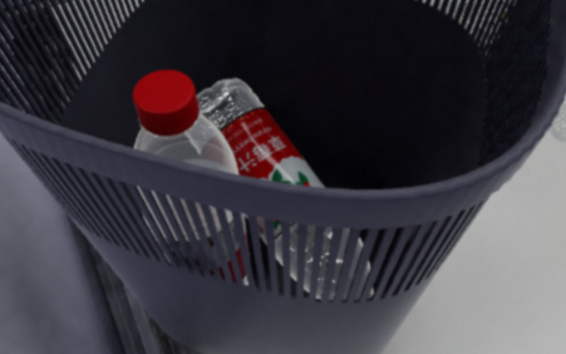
1. Which is nearer to us in this shot, the grey bin at pixel x=412, y=68 or the point at x=275, y=325?
the point at x=275, y=325
2. The point at x=311, y=25 or the point at x=308, y=193: which one is farther away from the camera?
the point at x=311, y=25
3. So how far away from us is the point at x=293, y=349 in this picture?
33.6 centimeters
4. Say the depth of the point at x=521, y=175.
52.9 centimeters
5. distance from the grey bin at pixel x=412, y=68 to the point at x=436, y=192?
26.5 centimeters
